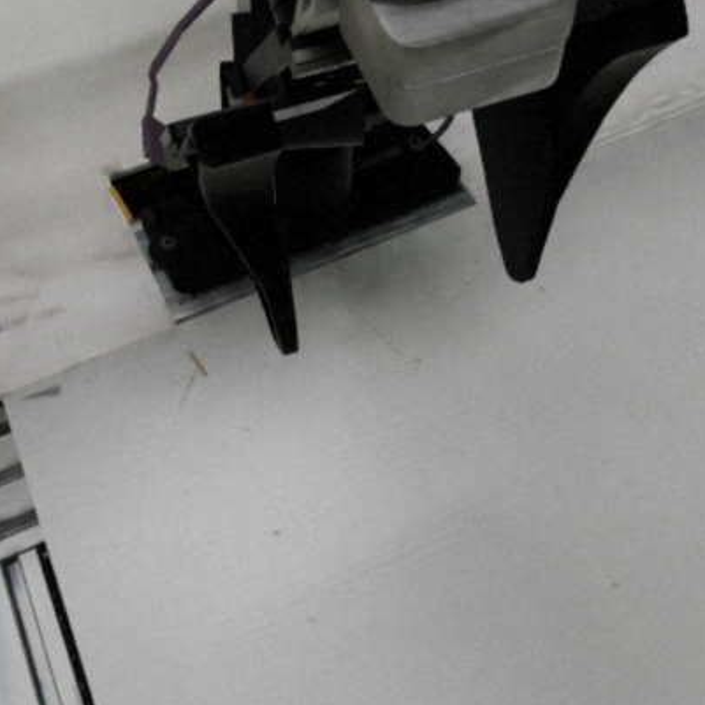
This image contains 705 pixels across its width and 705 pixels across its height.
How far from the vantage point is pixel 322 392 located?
1.713ft

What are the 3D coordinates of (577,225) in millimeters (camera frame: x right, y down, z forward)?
(138, -80, 591)

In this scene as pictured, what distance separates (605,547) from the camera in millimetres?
481

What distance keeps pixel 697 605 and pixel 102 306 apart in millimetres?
345

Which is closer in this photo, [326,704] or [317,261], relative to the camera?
[326,704]

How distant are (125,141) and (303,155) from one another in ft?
0.544

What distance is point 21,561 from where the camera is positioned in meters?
0.482

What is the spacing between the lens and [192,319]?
1.794 feet

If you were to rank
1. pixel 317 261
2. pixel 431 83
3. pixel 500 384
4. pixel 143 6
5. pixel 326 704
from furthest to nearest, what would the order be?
pixel 143 6 > pixel 317 261 > pixel 500 384 > pixel 326 704 > pixel 431 83

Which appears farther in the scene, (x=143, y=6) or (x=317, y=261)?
(x=143, y=6)

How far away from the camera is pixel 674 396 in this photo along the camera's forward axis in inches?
20.75

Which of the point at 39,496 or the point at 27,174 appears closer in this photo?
the point at 39,496

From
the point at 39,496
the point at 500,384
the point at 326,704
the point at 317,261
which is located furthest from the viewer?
the point at 317,261

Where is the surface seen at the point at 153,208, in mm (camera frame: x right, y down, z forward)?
(-126, -91, 574)

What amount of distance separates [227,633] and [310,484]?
0.279 ft

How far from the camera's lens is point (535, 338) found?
0.545 meters

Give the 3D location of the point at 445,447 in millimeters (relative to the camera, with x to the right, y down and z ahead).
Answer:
(47, 48, 507)

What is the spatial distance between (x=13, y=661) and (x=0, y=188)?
303 mm

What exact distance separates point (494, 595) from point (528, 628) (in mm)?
20

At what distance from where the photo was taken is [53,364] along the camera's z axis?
521mm

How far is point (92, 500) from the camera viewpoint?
484mm

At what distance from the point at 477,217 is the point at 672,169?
0.435ft

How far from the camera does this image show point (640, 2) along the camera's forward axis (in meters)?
0.252
